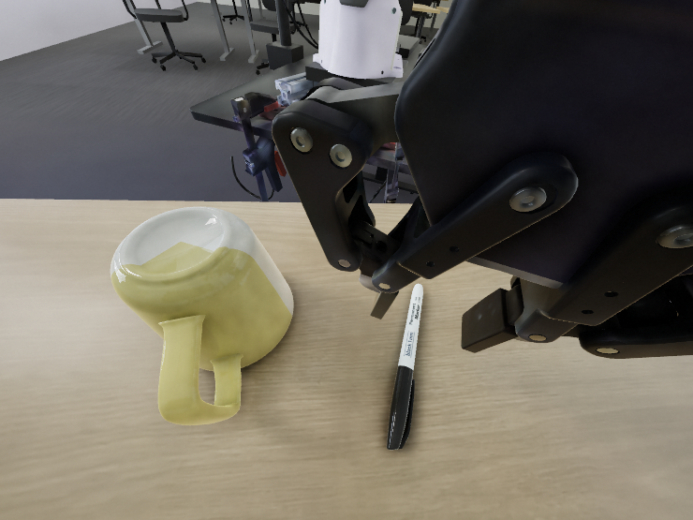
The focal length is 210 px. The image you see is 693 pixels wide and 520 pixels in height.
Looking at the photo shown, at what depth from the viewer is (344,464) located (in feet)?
0.482

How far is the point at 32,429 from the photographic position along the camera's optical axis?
0.148m

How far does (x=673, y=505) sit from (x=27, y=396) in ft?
1.501

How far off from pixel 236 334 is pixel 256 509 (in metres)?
0.104

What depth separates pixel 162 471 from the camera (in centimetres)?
14.0

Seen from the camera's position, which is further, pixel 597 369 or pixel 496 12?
pixel 597 369

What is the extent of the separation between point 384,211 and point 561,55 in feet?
0.915

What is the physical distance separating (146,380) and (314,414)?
5.16 inches

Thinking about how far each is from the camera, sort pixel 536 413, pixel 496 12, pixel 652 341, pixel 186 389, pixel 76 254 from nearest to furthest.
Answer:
pixel 496 12, pixel 652 341, pixel 186 389, pixel 536 413, pixel 76 254

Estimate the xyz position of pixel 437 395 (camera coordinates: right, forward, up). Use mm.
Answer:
(75, 174, -110)

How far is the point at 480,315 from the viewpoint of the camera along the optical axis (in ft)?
0.359

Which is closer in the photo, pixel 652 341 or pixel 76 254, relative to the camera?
pixel 652 341

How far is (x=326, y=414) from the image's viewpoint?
16.2 cm

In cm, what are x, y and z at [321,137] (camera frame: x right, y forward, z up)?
(-0.5, 4.7, 2.7)

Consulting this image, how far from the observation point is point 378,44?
367 mm

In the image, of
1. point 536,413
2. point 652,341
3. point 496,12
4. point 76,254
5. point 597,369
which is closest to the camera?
point 496,12

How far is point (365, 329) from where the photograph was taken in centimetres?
20.2

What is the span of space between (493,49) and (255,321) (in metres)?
0.162

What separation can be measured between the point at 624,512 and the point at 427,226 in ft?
0.815

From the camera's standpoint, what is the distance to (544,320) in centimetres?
7.1

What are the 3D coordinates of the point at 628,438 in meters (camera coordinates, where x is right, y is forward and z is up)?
(0.221, 0.165, -0.140)

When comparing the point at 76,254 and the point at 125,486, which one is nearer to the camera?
the point at 125,486

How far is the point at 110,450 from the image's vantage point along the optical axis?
0.472ft
